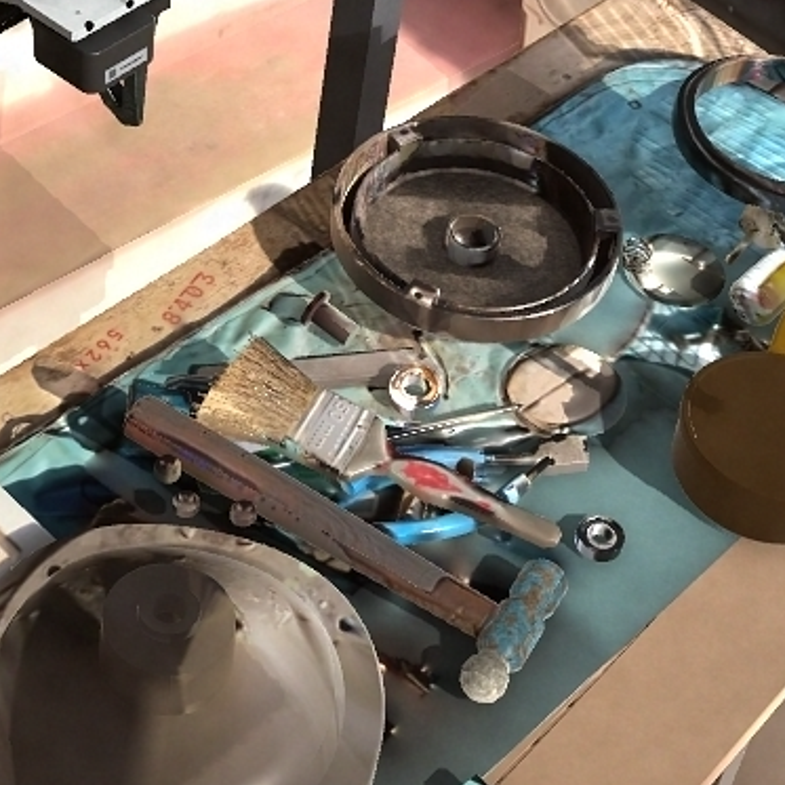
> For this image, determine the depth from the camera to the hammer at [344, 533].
1.23m
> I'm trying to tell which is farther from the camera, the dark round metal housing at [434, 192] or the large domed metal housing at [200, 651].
the dark round metal housing
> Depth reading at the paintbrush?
1.29m
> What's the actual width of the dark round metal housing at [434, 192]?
0.19m
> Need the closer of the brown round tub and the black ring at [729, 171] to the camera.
the brown round tub
